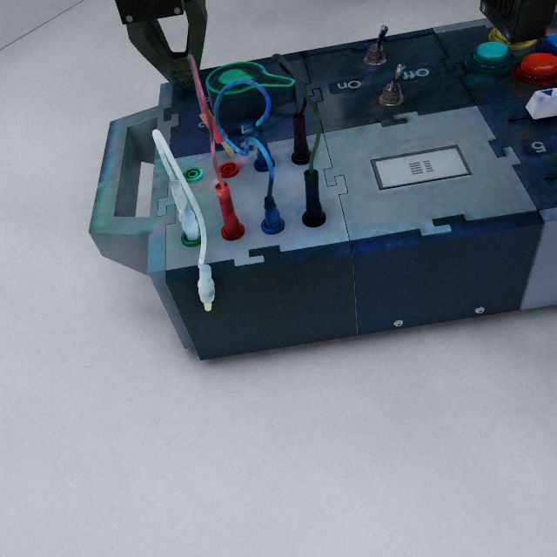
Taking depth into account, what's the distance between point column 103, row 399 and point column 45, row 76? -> Straight line: 17.8 inches.
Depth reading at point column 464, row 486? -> The depth is 11.9 inches.
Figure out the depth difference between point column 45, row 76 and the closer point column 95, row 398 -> Point column 45, row 76 sits 11.6 inches further back.
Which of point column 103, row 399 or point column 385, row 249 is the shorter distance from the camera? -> Point column 385, row 249 is in front.
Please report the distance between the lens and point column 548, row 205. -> Point column 548, row 205 sits about 12.3 inches away.
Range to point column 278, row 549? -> Around 11.6 inches.
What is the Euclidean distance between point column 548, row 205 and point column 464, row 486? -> Roughly 6.0 inches in a straight line.
